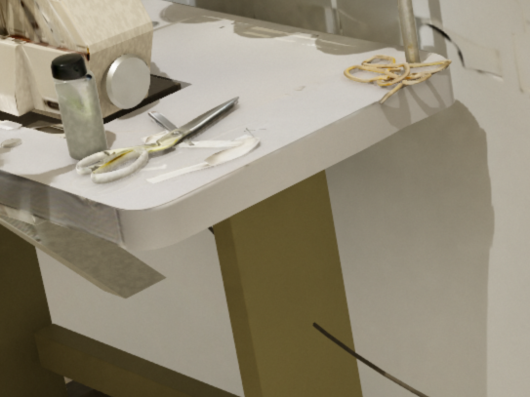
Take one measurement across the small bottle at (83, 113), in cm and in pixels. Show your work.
Physical size ≈ 4.6 cm
Endpoints: (61, 119), (101, 110)
Apparent size = √((101 − 61)² + (119 − 110)²) = 41 px
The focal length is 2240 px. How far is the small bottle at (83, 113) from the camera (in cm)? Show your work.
Distance = focal length × physical size / apparent size = 2240 × 4.6 / 41 = 251.3 cm
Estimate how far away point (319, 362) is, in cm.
282.2
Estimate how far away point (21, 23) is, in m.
2.666
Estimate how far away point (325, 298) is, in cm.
280.9
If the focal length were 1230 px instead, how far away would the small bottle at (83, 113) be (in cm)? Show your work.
Distance = focal length × physical size / apparent size = 1230 × 4.6 / 41 = 138.0 cm
